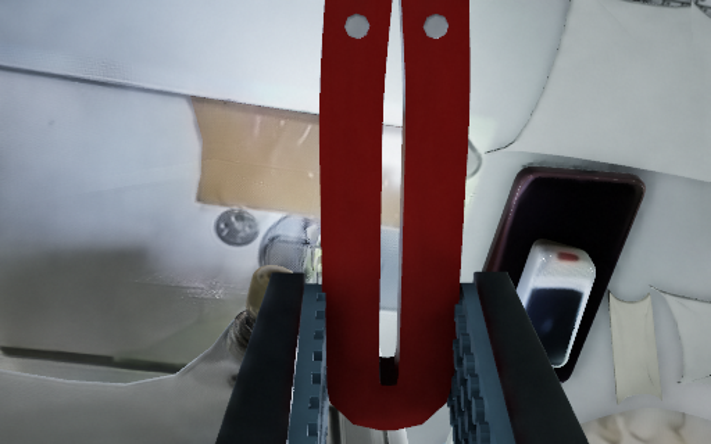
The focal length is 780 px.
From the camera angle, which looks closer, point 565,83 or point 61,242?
point 565,83

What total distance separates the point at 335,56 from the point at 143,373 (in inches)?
16.81

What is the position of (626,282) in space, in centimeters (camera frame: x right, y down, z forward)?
(16.6, 3.7, 47.7)

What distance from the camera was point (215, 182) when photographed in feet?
1.366

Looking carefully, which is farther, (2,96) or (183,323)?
(183,323)

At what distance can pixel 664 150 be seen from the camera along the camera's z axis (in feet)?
1.397

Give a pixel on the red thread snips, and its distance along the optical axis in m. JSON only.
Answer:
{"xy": [353, 36], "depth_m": 0.093}

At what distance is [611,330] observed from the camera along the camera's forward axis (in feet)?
1.619

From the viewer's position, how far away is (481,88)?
0.401 meters

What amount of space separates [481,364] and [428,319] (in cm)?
1.6

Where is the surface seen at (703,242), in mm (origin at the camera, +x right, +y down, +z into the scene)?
(207, 12, 465)

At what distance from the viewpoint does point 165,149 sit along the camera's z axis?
0.405 metres

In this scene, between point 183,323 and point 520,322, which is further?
point 183,323

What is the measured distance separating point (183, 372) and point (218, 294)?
0.154 meters

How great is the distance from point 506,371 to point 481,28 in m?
0.318

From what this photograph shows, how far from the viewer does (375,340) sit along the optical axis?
4.33 inches

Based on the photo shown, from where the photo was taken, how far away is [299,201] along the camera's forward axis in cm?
42.7

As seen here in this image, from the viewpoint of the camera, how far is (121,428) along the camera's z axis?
26.9cm
